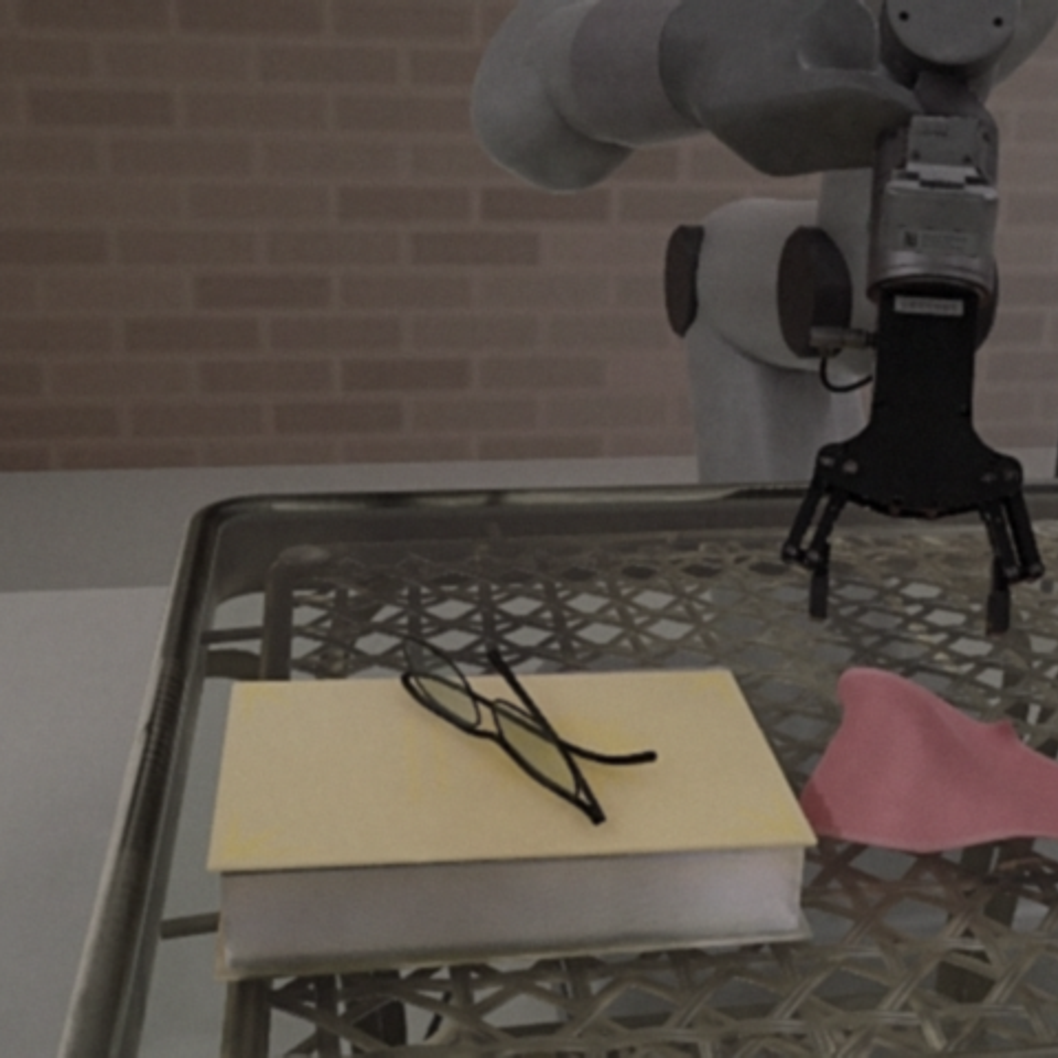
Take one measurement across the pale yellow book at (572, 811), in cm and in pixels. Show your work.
Actual size ≈ 22.4 cm
Opposite edges: (211, 833), (795, 798)
Size in the image = √((795 - 211)² + (833 - 798)²) = 585 px
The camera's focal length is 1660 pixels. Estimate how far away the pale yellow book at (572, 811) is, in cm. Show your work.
Distance = focal length × actual size / size in the image = 1660 × 22.4 / 585 = 63.6 cm
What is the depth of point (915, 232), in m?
0.616
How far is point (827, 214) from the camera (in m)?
1.281
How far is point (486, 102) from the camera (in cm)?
102.0
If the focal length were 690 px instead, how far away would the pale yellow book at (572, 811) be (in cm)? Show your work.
Distance = focal length × actual size / size in the image = 690 × 22.4 / 585 = 26.4 cm
